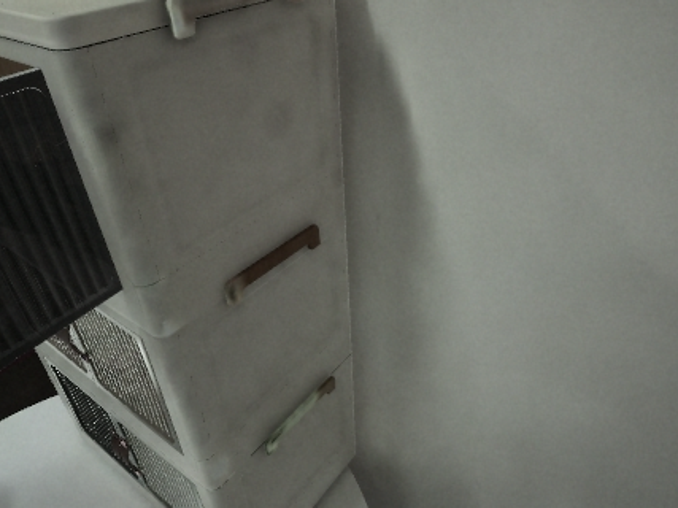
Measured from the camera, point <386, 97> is 59 cm away.
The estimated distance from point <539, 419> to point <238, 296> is 42 cm.
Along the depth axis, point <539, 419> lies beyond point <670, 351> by 16 cm.
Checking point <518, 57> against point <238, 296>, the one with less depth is point <518, 57>.
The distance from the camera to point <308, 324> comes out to 71 cm.
